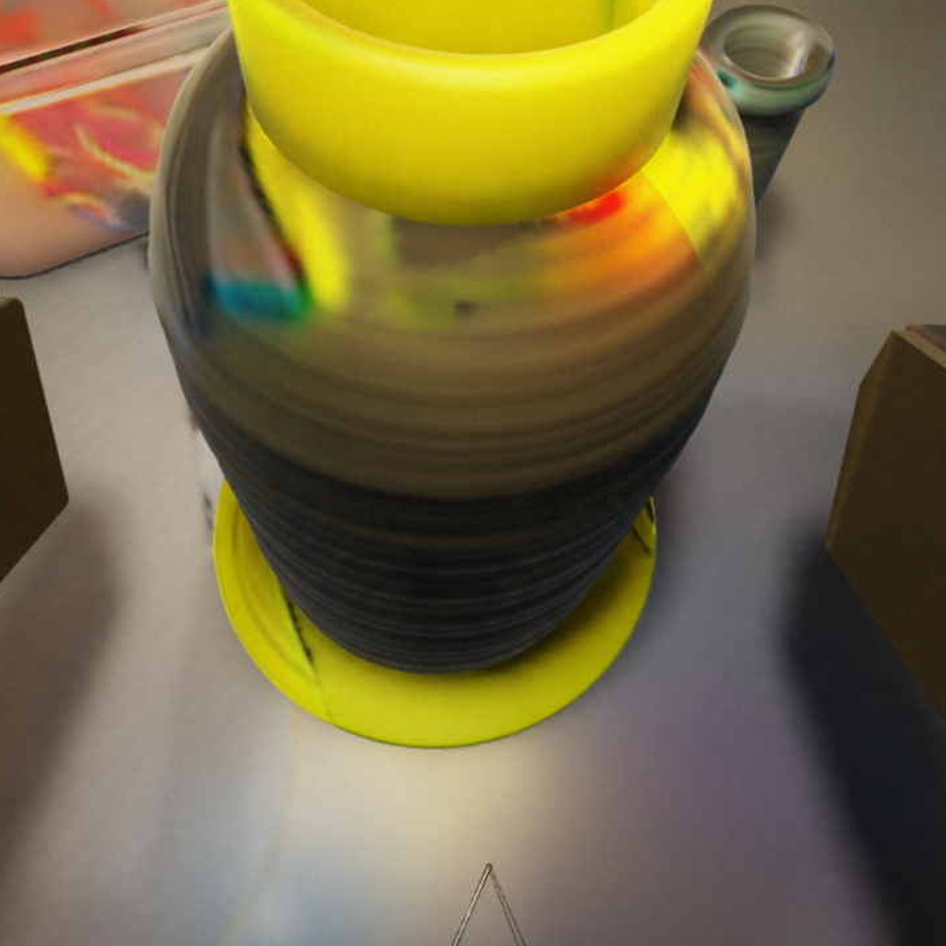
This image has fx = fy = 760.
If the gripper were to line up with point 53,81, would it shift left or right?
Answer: left
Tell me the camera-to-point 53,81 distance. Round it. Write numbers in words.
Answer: twelve centimetres
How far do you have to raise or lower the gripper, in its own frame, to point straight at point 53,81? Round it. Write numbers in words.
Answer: up three centimetres
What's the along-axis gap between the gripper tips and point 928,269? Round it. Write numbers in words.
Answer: nine centimetres
